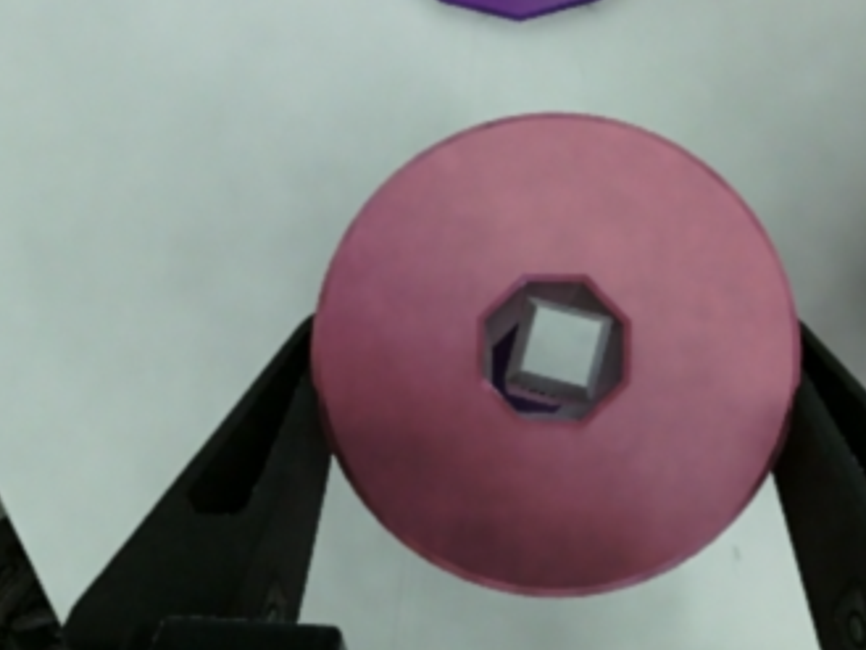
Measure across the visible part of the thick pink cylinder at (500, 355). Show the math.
Physical size ≈ 7.4 cm
Opposite edges: (311, 355), (800, 355)
Apparent size = 800 - 311 = 489 px
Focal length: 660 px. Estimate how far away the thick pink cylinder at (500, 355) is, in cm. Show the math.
Distance = focal length × physical size / apparent size = 660 × 7.4 / 489 = 10.0 cm
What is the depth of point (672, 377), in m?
0.099
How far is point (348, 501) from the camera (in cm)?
20.6
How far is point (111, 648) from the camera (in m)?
0.066
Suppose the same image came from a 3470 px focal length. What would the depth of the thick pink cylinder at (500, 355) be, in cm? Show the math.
Distance = focal length × physical size / apparent size = 3470 × 7.4 / 489 = 52.5 cm
